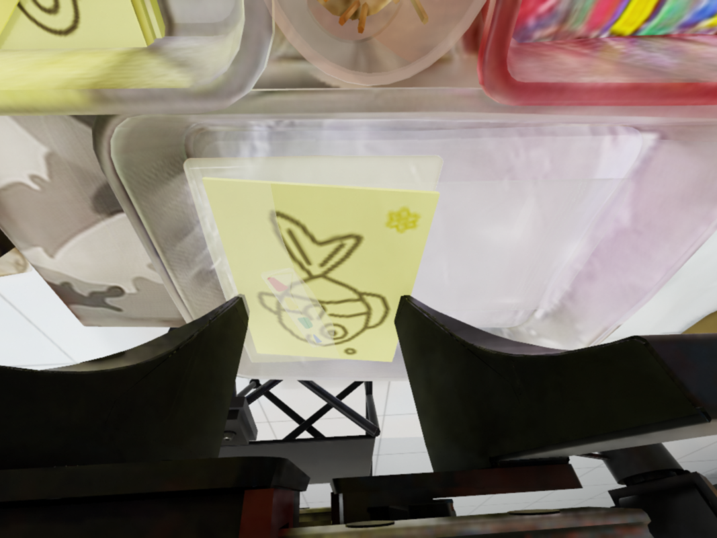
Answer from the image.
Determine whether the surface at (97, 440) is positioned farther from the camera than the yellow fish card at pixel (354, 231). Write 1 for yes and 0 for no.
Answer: 0
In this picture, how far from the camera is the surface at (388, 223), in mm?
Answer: 110
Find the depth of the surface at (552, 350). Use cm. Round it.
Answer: 7
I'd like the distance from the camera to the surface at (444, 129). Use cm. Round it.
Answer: 14
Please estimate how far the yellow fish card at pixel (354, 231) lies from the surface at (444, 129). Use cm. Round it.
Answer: 8
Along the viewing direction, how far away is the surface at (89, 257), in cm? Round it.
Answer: 18
